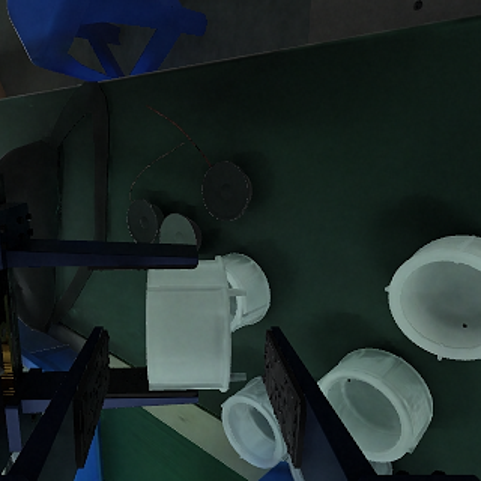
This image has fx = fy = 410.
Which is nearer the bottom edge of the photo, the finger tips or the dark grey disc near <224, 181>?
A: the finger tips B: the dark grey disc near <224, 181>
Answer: A
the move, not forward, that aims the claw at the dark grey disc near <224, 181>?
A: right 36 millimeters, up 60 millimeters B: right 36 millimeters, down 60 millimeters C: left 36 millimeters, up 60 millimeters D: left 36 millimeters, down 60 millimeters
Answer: A
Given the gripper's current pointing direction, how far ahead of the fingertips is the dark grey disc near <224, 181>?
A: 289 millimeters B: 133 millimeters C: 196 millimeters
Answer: C
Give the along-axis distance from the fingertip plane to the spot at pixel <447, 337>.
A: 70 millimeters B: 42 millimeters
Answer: A
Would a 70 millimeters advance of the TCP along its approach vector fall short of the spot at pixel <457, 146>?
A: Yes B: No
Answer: A
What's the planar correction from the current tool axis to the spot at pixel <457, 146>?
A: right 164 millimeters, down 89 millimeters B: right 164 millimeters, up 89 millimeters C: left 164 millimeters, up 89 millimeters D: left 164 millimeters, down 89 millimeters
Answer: B
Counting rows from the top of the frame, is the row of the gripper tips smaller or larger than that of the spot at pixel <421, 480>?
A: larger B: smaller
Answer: B
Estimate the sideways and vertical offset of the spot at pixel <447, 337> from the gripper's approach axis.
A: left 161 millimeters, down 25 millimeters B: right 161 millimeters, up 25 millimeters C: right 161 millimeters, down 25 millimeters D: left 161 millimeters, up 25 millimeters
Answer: C
